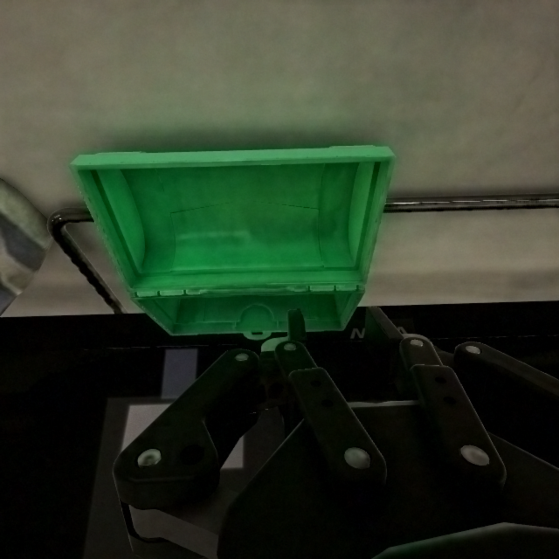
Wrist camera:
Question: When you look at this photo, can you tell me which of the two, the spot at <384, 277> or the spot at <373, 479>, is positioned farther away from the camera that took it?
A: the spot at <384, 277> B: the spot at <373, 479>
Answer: A

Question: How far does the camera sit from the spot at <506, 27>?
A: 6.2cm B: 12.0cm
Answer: B

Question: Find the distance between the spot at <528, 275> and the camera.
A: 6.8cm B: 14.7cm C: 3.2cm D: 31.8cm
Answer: D

